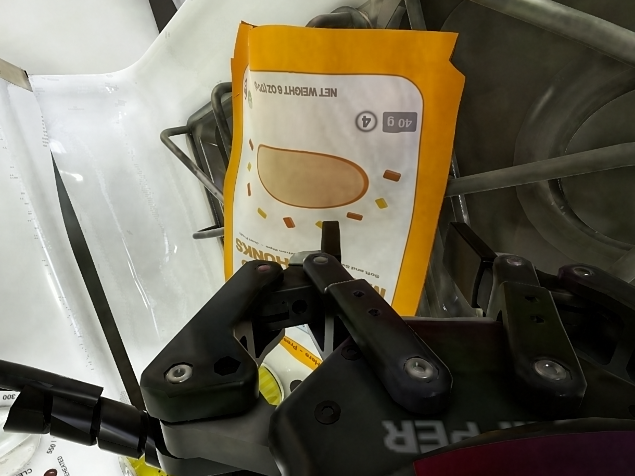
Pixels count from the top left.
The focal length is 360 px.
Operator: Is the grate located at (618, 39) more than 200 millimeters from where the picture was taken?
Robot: nope
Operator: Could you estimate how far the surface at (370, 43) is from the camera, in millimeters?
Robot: 140 millimeters
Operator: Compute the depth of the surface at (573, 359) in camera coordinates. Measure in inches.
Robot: 3 inches
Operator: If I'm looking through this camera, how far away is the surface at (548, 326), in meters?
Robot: 0.08 meters
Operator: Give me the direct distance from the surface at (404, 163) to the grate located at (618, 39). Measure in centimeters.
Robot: 8 centimeters
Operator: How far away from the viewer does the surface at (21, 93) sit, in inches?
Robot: 12 inches
